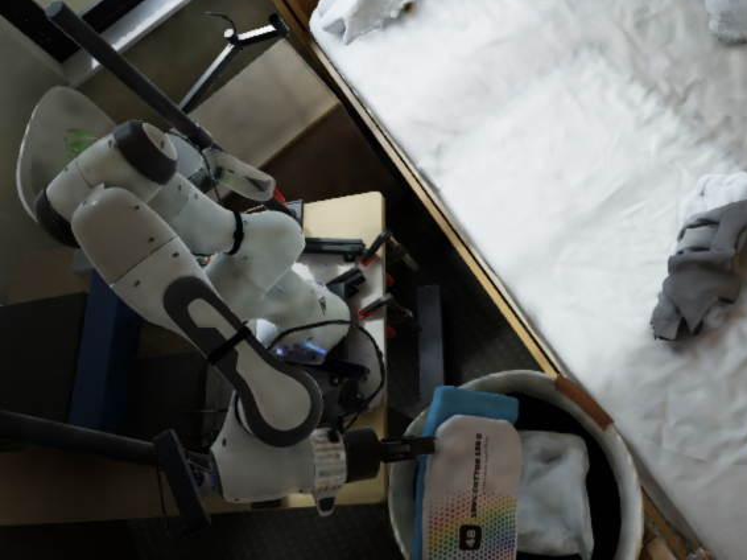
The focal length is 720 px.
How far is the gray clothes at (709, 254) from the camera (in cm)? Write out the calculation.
Physical size ≈ 29.7 cm
Edges: (683, 339), (726, 204)
Size in the image = √((726 - 683)² + (339 - 204)²) = 142 px
Depth = focal length × physical size / size in the image = 720 × 29.7 / 142 = 150.6 cm
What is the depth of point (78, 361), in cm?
173.9
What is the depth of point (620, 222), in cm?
165.8
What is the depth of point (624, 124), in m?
1.752
